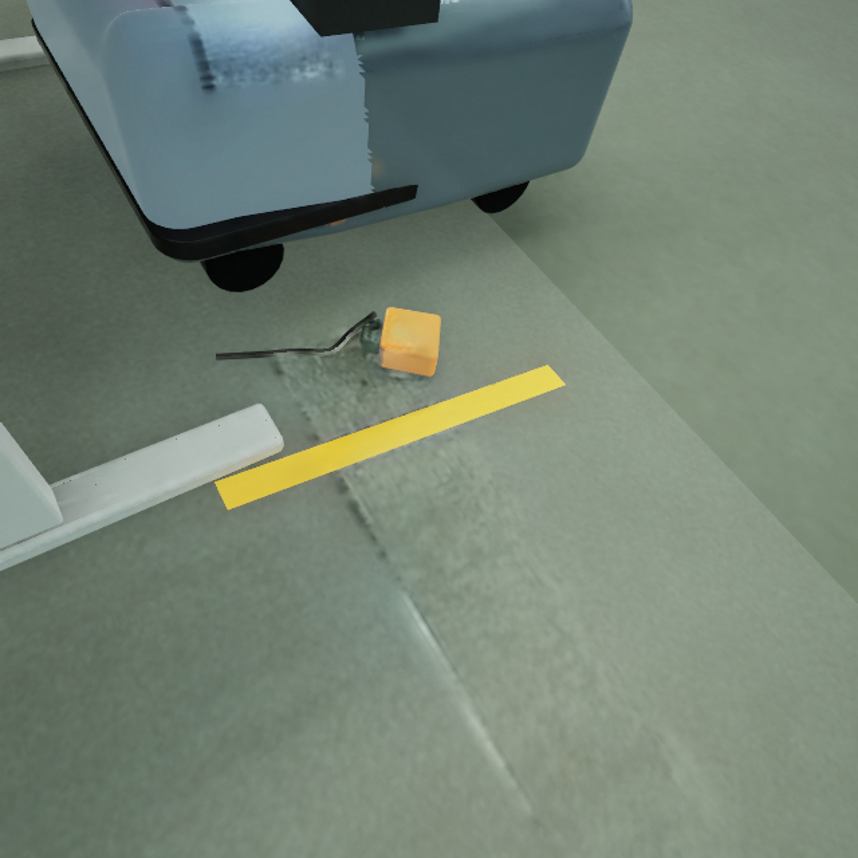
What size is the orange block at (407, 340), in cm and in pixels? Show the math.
True size: about 11.5 cm
Edge pixels: (360, 333), (438, 346)
Apparent size = sqrt((438 - 360)^2 + (346 - 333)^2) = 79 px
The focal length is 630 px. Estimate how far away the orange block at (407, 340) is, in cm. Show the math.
Distance = focal length * true size / apparent size = 630 * 11.5 / 79 = 91.7 cm
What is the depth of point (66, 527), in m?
0.70
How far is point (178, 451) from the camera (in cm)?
77.2
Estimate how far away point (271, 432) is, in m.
0.80
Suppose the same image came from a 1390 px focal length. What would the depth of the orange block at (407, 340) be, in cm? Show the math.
Distance = focal length * true size / apparent size = 1390 * 11.5 / 79 = 202.3 cm
